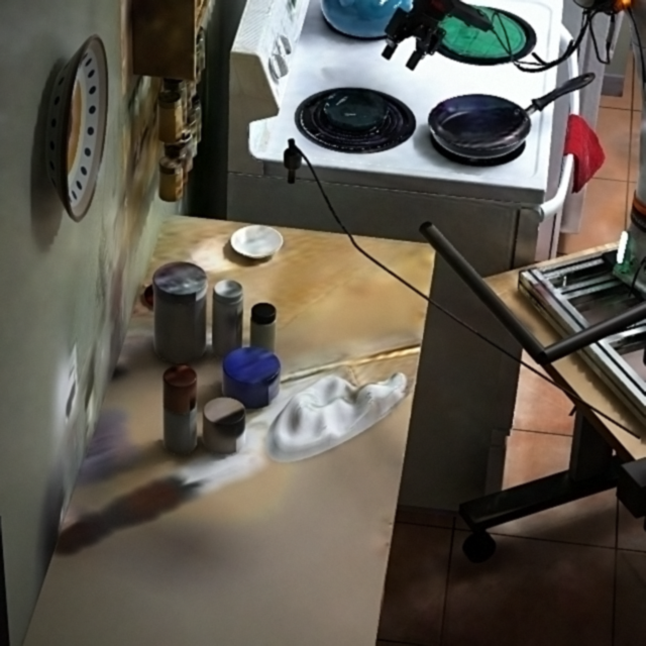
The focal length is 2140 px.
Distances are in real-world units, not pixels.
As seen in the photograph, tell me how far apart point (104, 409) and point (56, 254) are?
56.4cm

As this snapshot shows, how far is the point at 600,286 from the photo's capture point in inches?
165.12

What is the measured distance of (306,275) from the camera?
13.044ft

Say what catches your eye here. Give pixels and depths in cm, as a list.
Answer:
- large grey cylindrical container (174, 317): 369.5 cm
- slim grey jar (232, 320): 372.1 cm
- blue tub (252, 380): 364.1 cm
- small beige-grey tub (215, 419): 354.6 cm
- black frying pan (509, 121): 437.5 cm
- white oven door handle (546, 210): 426.3 cm

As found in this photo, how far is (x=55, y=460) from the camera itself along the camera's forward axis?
3.33 meters

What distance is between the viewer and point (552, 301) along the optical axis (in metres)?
4.15

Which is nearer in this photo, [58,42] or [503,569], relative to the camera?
[58,42]

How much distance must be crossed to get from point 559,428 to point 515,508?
466mm

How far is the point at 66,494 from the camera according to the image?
344.8 cm

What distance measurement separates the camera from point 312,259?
4013mm

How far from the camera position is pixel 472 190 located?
166.70 inches

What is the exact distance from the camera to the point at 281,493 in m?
3.51

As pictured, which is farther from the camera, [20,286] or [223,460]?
[223,460]

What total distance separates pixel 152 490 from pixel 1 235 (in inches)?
32.36

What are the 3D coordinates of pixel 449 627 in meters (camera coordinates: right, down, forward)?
(0.268, 0.644, 4.534)

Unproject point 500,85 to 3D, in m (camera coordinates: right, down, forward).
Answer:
(0.374, -0.501, 4.517)

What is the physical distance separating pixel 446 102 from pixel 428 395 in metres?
0.64
